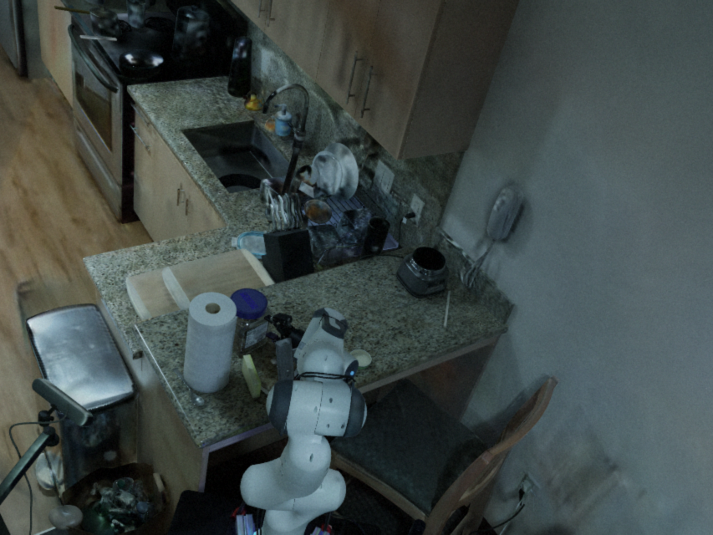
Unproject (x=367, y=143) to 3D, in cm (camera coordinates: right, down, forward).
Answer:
(4.5, -51.4, 309.1)

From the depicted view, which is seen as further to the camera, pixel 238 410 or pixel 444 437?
pixel 444 437

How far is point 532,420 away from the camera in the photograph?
227.4 centimetres

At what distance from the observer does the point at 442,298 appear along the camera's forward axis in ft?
8.978

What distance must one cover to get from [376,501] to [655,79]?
2.032 metres

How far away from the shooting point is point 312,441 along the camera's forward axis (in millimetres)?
1592

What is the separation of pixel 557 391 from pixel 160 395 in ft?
4.359

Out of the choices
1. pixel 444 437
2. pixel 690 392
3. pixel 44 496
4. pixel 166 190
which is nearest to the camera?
pixel 690 392

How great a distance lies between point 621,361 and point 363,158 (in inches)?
55.61

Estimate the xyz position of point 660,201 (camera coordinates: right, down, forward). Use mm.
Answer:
(849, -185, 2058)

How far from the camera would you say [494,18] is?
2.305m

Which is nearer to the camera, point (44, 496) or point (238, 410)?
point (238, 410)

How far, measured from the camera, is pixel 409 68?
91.72 inches

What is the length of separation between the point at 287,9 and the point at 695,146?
5.252ft

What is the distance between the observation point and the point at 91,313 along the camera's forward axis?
9.109 ft

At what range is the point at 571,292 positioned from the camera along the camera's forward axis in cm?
241.0

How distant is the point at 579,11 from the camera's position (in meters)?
2.137
